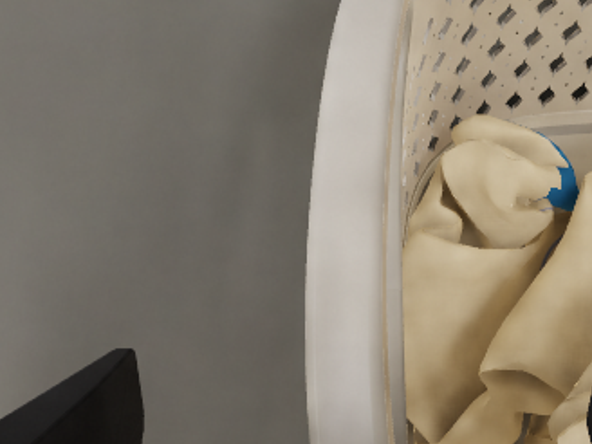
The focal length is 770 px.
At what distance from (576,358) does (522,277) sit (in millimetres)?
60

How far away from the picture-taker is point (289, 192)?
0.28 metres

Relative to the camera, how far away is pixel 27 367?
0.873ft

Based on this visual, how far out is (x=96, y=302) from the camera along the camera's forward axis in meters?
0.27

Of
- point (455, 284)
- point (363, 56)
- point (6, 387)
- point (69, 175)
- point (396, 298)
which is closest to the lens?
point (363, 56)

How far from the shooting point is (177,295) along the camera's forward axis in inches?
10.71

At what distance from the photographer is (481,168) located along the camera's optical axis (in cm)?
23.6

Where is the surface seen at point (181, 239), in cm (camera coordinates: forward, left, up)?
(27.8, 4.1, -0.6)

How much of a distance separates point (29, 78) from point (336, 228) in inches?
9.04

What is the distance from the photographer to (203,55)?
29.8cm

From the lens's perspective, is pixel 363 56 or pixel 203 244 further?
pixel 203 244

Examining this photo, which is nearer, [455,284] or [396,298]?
[396,298]

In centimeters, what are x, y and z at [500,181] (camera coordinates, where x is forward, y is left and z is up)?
(23.3, -6.2, 1.2)

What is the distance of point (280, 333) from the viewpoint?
0.877 feet

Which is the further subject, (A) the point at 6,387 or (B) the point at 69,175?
(B) the point at 69,175

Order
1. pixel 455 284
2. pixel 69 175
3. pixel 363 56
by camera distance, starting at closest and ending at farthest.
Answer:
1. pixel 363 56
2. pixel 455 284
3. pixel 69 175

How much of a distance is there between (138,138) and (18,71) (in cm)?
5.4

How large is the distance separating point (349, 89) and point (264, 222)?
0.17m

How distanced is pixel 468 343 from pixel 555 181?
57 millimetres

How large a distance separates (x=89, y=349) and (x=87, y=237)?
0.04 metres

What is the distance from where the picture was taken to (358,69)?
0.11 m

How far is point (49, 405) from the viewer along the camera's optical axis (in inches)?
3.38

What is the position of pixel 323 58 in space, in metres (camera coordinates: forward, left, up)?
(0.297, -0.011, 0.062)
